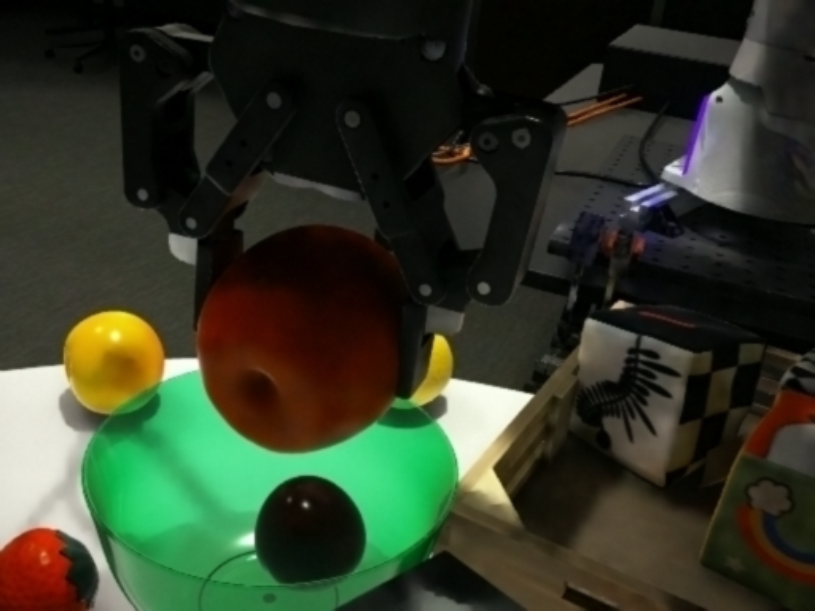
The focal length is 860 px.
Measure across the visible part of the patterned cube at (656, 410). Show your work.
Actual size: about 10.8 cm
Opposite edges: (639, 478), (682, 308)
Size in the image = sqrt((682 - 639)^2 + (478 - 308)^2) = 175 px
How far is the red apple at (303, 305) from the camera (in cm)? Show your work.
Actual size: about 7.7 cm
Opposite edges: (286, 453), (314, 224)
Size in the image = sqrt((314 - 286)^2 + (453 - 224)^2) = 231 px
Depth = focal length * actual size / size in the image = 860 * 7.7 / 231 = 28.7 cm
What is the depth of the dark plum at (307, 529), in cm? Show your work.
Actual size: about 5.0 cm
Opposite edges: (254, 529), (365, 529)
Size in the image = 365 - 254 = 111 px
Depth = focal length * actual size / size in the image = 860 * 5.0 / 111 = 38.7 cm
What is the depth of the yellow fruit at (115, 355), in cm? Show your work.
Actual size: about 5.6 cm
Opposite edges: (70, 384), (154, 331)
Size in the image = sqrt((154 - 70)^2 + (384 - 331)^2) = 99 px
Depth = focal length * actual size / size in the image = 860 * 5.6 / 99 = 48.6 cm
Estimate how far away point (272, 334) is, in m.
0.262
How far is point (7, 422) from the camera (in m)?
0.493
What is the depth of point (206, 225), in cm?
28.7
